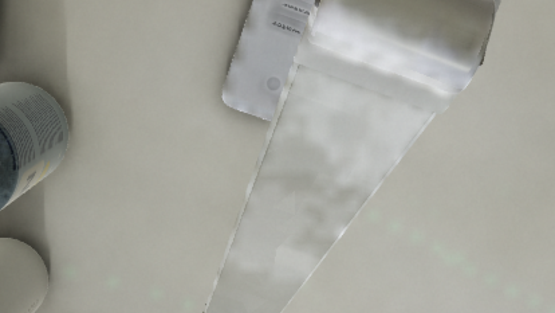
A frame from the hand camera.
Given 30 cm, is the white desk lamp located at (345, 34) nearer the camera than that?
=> yes
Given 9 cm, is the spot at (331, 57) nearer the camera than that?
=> no
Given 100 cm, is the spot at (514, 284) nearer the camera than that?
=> yes
